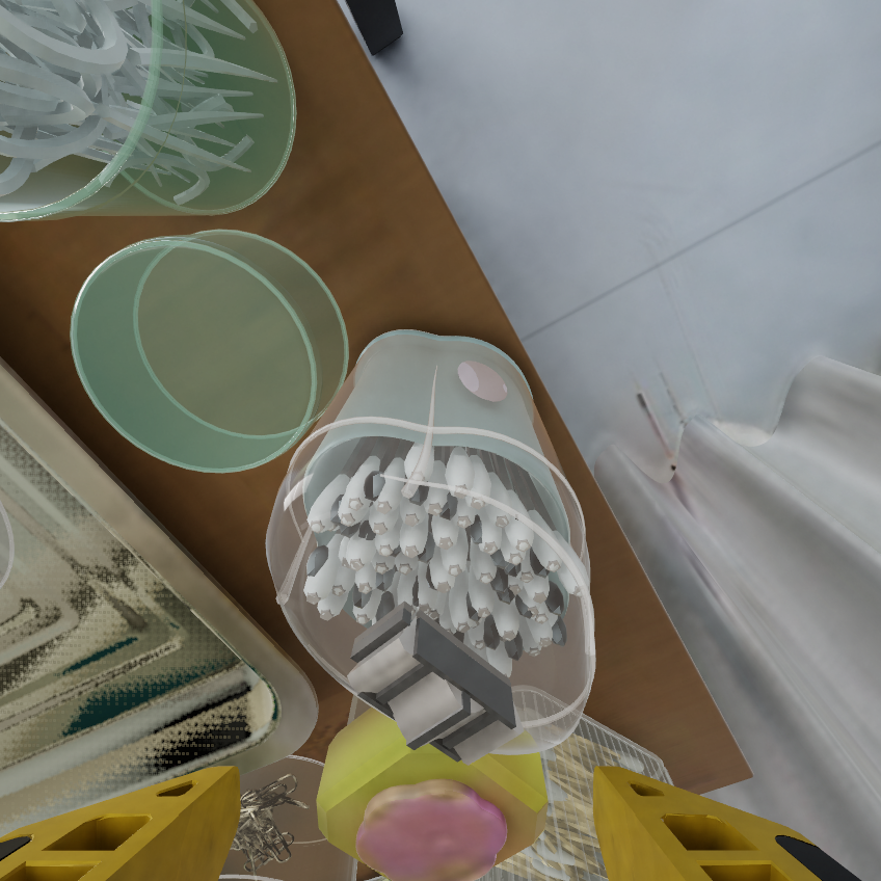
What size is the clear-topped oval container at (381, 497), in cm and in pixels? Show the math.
Actual size ~ 8.8 cm
Edges: (388, 336), (467, 764)
Apparent size = sqrt((467 - 388)**2 + (764 - 336)**2) = 435 px
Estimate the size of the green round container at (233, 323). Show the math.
Actual size ~ 5.9 cm
Edges: (195, 232), (226, 472)
Apparent size = sqrt((226 - 195)**2 + (472 - 232)**2) = 242 px
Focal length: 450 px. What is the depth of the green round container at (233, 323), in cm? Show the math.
Distance = focal length * actual size / apparent size = 450 * 5.9 / 242 = 11.0 cm
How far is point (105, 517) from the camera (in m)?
0.129
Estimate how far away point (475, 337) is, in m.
0.136
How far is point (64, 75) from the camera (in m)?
0.066
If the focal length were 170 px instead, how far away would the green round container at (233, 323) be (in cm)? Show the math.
Distance = focal length * actual size / apparent size = 170 * 5.9 / 242 = 4.1 cm
